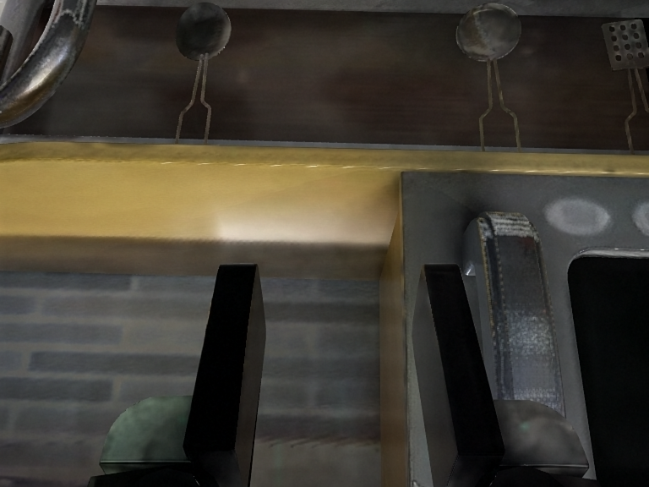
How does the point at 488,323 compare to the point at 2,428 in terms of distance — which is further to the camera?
the point at 2,428

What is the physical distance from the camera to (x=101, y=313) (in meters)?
0.34

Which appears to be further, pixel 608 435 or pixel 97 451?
pixel 97 451

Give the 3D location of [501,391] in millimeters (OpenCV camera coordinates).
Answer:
(51, 43, 164)

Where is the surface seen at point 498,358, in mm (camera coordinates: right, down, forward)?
(51, 34, 168)

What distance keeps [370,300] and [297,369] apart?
61 mm

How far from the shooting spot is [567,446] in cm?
7.8

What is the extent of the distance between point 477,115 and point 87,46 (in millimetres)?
313

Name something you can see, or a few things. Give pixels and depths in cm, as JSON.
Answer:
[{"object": "faucet", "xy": [73, 29], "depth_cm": 28.2}, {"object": "grey metal disc", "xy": [492, 32], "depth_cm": 38.9}]

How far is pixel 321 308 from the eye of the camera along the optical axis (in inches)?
13.59

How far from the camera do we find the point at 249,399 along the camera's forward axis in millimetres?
94

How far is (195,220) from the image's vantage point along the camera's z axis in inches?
10.89

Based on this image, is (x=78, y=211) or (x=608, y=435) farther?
(x=78, y=211)

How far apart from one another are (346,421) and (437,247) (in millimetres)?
146

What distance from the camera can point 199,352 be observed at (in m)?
0.34

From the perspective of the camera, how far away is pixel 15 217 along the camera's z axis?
28.0 centimetres

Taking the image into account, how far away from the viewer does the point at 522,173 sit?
0.23 meters

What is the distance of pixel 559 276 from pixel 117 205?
19.4cm
